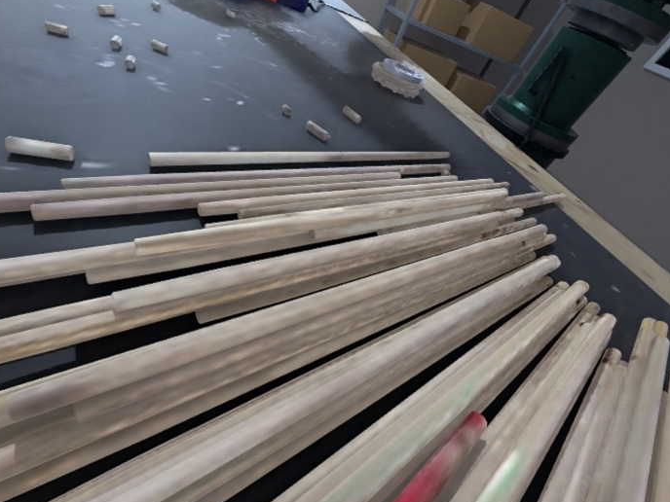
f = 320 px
Query: Give me the depth of the point at (83, 161). Measure in cm.
Result: roughly 10.4 centimeters
Query: Can you tell me whether the point at (530, 293) or the point at (507, 348) is closer to the camera?
Result: the point at (507, 348)
Query: Compared with the point at (42, 32), is the point at (38, 159) farther from the camera? Yes or no?
Result: no
Query: Estimate the distance between the camera and the point at (332, 431). Measure in cm.
Result: roughly 7.4 centimeters
Query: How far is the point at (17, 309) from me, looking through this camera (cm)?
Result: roughly 6.8 centimeters
Query: How much distance lies between the point at (17, 309) and the point at (38, 159), point to point (cm)?
Result: roughly 5.7 centimeters
